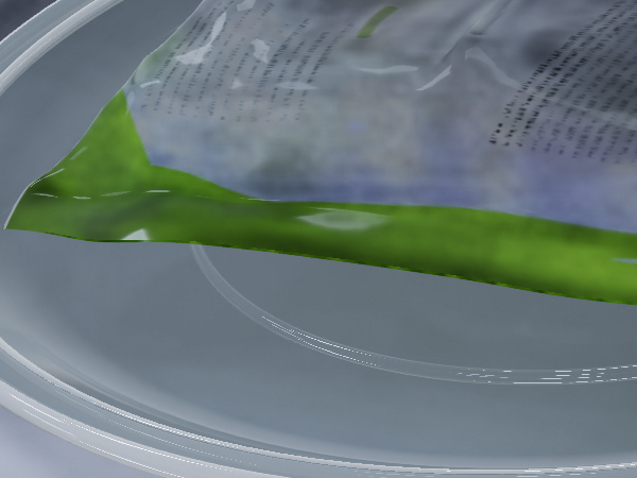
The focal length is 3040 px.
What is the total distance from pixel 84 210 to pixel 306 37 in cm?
4.6

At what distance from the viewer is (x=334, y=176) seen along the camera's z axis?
0.474 meters

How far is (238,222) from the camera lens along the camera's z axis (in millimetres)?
472

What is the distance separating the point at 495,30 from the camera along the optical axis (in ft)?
1.589

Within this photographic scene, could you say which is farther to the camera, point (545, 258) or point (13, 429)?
point (13, 429)

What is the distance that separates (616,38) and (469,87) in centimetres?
2.7

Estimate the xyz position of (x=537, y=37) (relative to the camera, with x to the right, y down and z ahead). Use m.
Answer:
(0.035, -0.032, 0.483)

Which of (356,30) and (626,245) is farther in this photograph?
(356,30)

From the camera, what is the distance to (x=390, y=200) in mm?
469

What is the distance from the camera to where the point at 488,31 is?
0.484m

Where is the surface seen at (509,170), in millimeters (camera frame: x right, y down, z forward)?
(29, -10, 463)

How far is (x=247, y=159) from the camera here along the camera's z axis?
1.579 ft

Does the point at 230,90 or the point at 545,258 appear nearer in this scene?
the point at 545,258

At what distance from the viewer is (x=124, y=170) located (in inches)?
19.23

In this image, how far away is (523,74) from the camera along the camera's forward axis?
474mm

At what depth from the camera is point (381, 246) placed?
18.20 inches

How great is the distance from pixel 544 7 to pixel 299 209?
0.057 metres

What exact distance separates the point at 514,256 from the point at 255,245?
1.61 inches

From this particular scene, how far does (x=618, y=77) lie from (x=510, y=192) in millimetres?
28

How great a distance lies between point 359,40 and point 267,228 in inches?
1.56

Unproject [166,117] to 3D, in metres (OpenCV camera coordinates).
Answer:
(-0.024, -0.020, 0.489)
